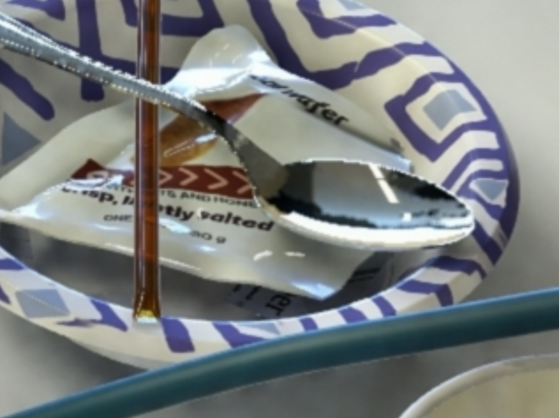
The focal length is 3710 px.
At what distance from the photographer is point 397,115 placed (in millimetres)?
934

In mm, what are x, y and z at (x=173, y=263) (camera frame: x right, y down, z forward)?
(-25, 13, 879)

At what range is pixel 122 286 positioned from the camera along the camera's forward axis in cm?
90.1

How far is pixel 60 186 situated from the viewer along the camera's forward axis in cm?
89.7

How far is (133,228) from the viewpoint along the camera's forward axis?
88.4 cm

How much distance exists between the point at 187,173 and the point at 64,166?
0.100ft

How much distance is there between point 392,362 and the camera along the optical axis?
897 millimetres

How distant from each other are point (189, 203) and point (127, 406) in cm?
16.0

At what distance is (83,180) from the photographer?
0.901 metres

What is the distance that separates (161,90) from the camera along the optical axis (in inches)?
35.38

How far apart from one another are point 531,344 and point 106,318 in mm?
119

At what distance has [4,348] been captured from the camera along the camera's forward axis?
2.911ft

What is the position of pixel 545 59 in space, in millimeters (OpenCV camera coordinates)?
(72, -40, 999)
